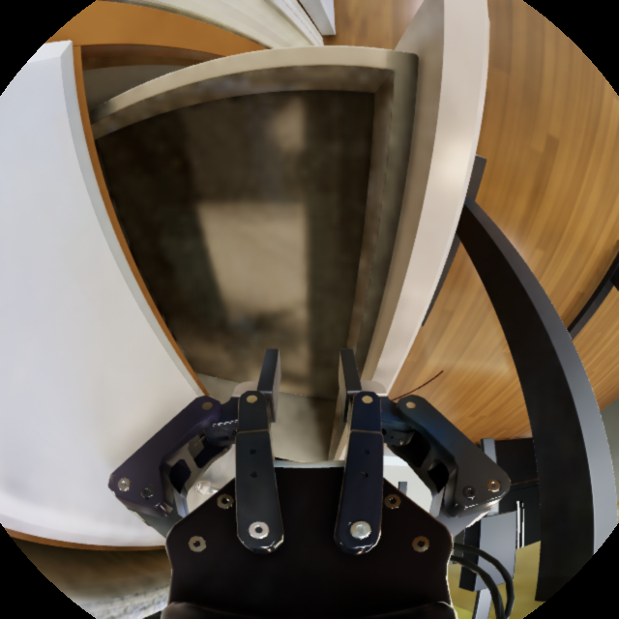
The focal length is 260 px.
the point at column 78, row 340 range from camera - 7.4 cm.
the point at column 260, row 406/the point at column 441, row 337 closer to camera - The point at column 260, row 406.
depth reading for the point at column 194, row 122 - 23.1 cm.
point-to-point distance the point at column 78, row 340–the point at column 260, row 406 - 8.0 cm.
